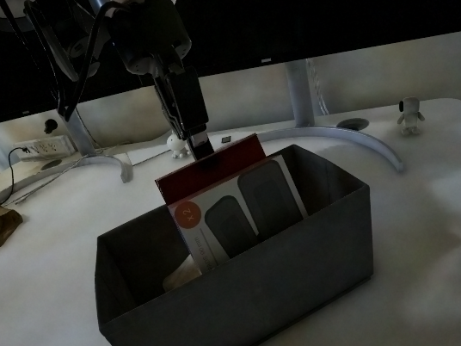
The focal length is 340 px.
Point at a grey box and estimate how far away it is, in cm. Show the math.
Pixel: (255, 309)
Endpoints: (101, 333), (369, 198)
Span in the image = sqrt((369 - 101)^2 + (333 - 198)^2) = 300 px
True span ≈ 28.1 cm
Distance = focal length * true span / span in the image = 340 * 28.1 / 300 = 31.8 cm
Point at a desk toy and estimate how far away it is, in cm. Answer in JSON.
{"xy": [412, 106], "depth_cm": 61.8}
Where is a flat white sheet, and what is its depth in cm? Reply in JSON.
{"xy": [137, 152], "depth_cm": 94.3}
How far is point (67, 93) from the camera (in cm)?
78.6
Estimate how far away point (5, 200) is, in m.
0.909
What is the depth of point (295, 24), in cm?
55.8
